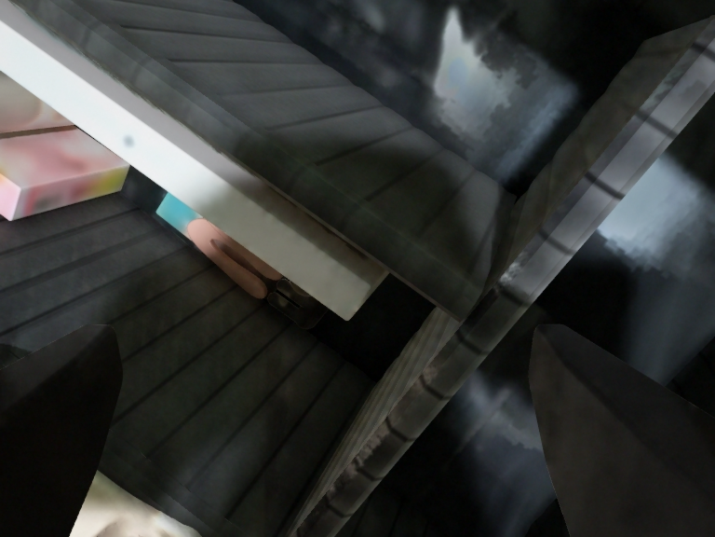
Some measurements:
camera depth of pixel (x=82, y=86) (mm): 199
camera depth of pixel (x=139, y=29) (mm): 179
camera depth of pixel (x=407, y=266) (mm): 156
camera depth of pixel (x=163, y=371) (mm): 242
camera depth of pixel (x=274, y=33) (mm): 274
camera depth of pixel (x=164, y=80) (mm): 160
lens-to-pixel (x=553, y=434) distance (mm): 93
